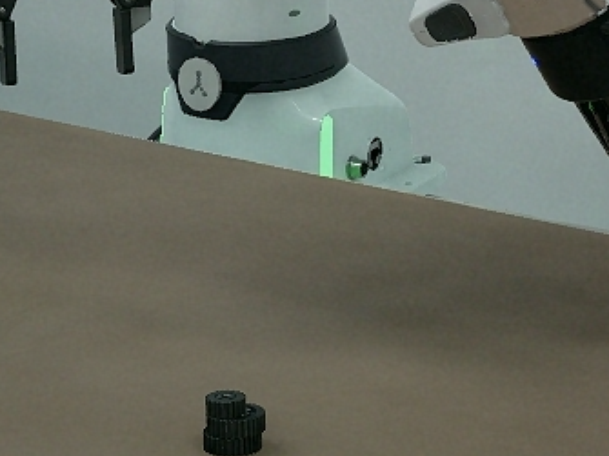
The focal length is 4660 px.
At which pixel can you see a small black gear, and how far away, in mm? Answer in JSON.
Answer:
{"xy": [235, 402], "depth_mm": 2542}

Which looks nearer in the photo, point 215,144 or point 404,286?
point 404,286

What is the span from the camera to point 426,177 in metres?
3.346

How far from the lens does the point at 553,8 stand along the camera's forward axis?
2.556m

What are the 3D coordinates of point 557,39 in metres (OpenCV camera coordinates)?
(0.140, -0.105, 2.582)

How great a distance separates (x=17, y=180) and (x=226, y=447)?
22.66 inches

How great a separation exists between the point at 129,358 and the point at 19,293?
15.1 centimetres

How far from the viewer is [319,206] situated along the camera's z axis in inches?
118.41

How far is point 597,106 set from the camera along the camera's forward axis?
2.643 metres

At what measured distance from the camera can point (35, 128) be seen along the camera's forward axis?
3207 mm

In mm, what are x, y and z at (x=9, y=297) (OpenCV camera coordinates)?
(-180, 42, 2839)

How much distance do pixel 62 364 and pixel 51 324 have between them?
7.7 cm

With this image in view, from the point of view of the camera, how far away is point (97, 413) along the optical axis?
8.617 feet

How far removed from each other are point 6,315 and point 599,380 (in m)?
0.379

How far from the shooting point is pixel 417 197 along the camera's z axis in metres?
3.021

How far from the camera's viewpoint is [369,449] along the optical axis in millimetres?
2556
